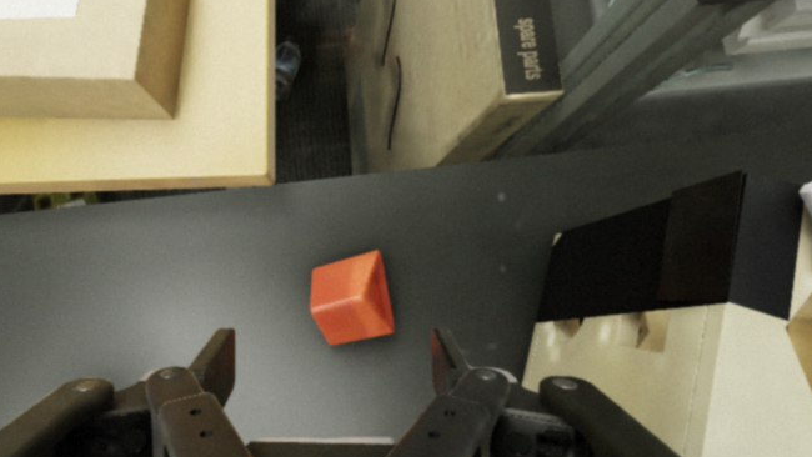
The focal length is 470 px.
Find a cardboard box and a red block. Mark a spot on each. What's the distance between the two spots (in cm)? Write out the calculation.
Cardboard box: pixel (118, 50), depth ≈ 23.5 cm
Red block: pixel (350, 287), depth ≈ 24.5 cm
Gap across the image ≈ 16.7 cm
Depth gap = 24.5 - 23.5 = 1.0 cm
Total distance = √(gap across the image² + depth gap²) = √(16.7² + 1.0²) = 16.7 cm
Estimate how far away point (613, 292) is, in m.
0.198
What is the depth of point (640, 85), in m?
0.328
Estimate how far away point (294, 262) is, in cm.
28.0
